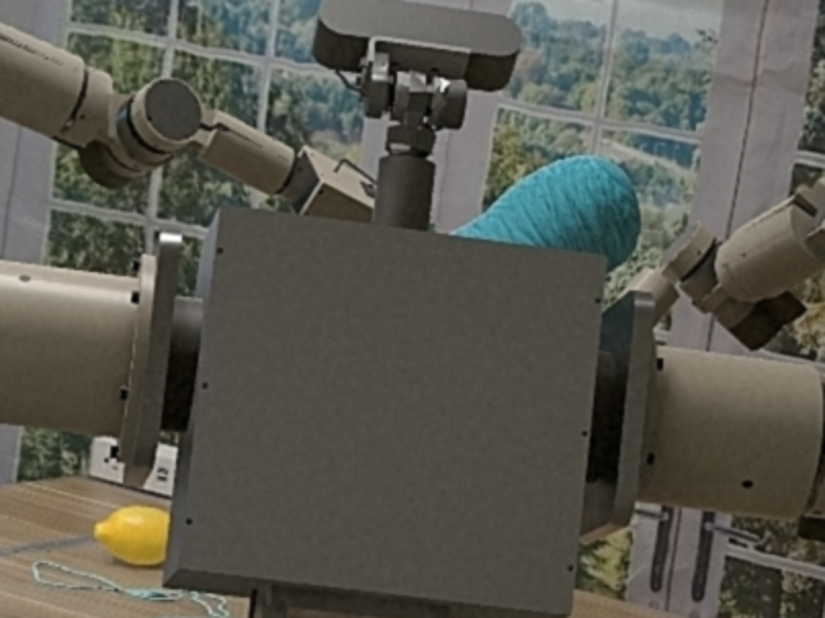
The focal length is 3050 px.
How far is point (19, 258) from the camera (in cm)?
350.5
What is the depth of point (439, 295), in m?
2.19
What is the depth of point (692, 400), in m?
2.24
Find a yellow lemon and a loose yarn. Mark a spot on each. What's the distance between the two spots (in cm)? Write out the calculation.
Yellow lemon: at (146, 533), depth ≈ 298.3 cm
Loose yarn: at (158, 594), depth ≈ 287.4 cm
Gap in the image plane ≈ 6.1 cm
Depth gap = 298.3 - 287.4 = 10.9 cm
Straight-line distance = √(gap in the image plane² + depth gap²) = √(6.1² + 10.9²) = 12.5 cm
